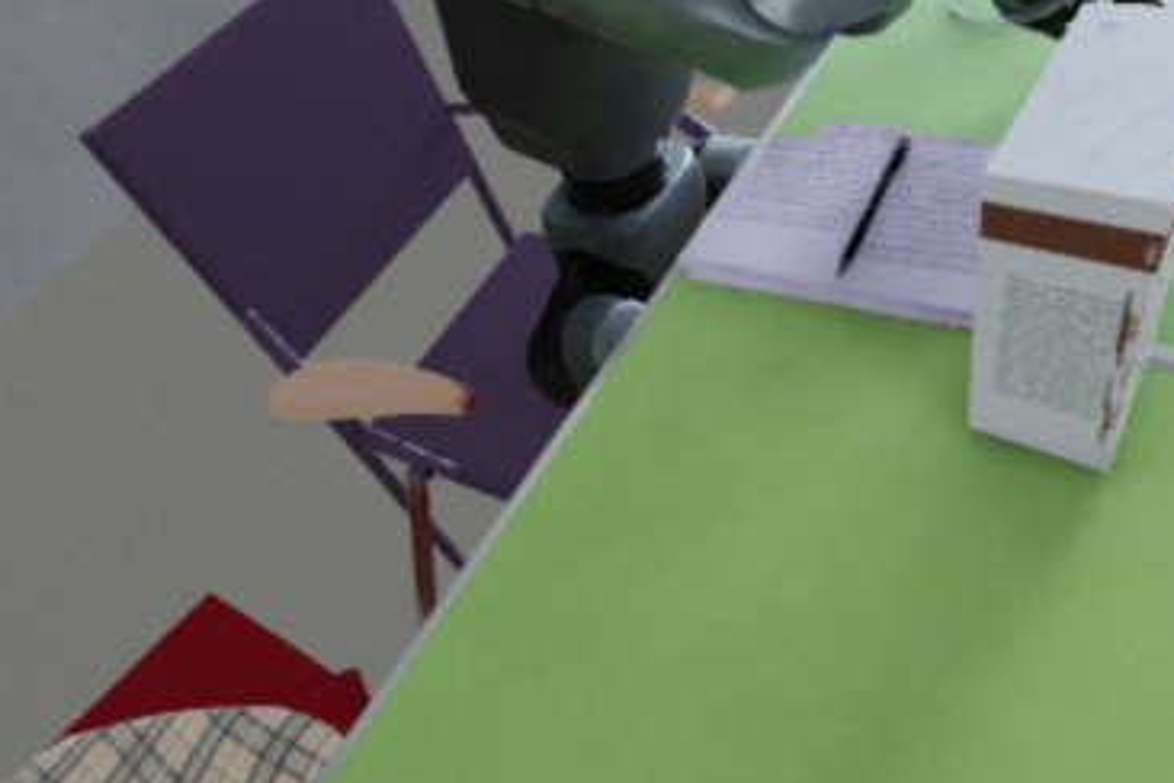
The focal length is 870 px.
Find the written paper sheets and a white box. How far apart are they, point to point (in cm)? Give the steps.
Written paper sheets: pixel (806, 235), depth ≈ 62.1 cm
White box: pixel (1056, 351), depth ≈ 40.5 cm
Difference across the image ≈ 9.7 cm
Depth difference = 62.1 − 40.5 = 21.6 cm
Straight-line distance = √(difference across the image² + depth difference²) = √(9.7² + 21.6²) = 23.7 cm
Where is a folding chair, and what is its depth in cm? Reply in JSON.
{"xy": [287, 187], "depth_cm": 98.4}
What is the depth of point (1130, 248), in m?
0.35
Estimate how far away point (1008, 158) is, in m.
0.36
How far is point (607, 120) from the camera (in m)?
0.59
